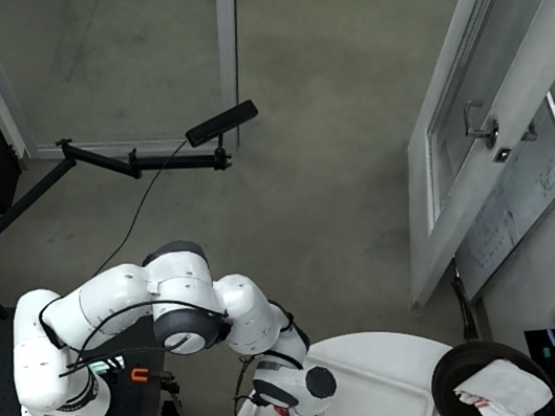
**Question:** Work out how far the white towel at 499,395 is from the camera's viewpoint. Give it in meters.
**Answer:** 1.52

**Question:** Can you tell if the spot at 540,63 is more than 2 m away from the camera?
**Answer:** No.

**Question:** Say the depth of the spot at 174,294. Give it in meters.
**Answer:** 0.94

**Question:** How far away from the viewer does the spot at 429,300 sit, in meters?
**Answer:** 2.61

